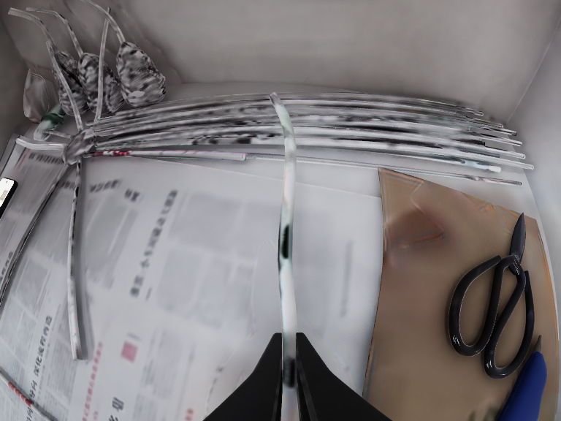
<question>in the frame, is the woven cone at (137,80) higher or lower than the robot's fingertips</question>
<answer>higher</answer>
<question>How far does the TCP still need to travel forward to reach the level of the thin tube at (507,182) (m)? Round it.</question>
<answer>0.14 m</answer>
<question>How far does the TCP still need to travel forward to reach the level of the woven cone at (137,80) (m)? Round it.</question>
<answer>0.23 m</answer>
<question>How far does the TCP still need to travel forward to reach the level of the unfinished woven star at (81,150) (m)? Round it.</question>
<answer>0.19 m</answer>
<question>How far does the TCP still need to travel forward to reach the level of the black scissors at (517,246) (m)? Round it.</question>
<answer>0.06 m</answer>
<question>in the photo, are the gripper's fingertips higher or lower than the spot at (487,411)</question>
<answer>higher</answer>
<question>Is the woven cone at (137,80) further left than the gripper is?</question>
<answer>yes</answer>
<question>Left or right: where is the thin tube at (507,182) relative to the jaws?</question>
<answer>right</answer>
